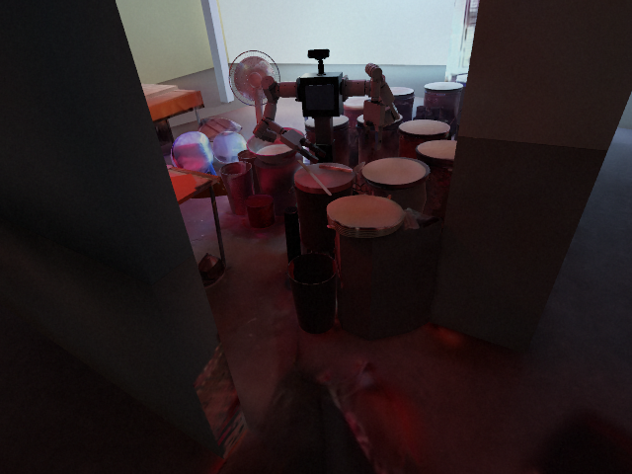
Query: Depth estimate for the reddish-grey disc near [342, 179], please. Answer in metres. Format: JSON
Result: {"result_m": 2.26}
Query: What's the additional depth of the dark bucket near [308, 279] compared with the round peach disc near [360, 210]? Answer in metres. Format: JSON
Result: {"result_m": 0.45}
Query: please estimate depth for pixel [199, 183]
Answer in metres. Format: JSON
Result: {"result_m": 2.37}
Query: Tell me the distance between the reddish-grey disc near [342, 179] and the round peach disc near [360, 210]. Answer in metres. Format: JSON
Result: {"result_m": 0.42}
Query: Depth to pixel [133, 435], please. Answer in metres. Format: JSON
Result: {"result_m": 1.80}
